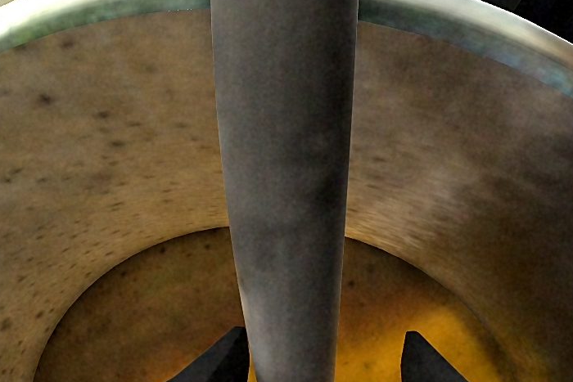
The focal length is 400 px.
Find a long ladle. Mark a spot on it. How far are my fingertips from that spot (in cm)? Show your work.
Where the fingertips would meet: at (325, 347), depth ~ 10.2 cm
Long ladle: at (296, 173), depth ~ 5.6 cm
Ahead = object depth - fingertip depth = 5.6 - 10.2 = -4.6 cm
Right of the fingertips ~ -0.2 cm
Down from the fingertips ~ -4.9 cm
Total distance = sqrt(ahead**2 + right**2 + down**2) = sqrt((-4.6)**2 + (-0.2)**2 + (-4.9)**2) = 6.7 cm
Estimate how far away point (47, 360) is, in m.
0.20
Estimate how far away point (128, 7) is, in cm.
6.8
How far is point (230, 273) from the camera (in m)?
0.24
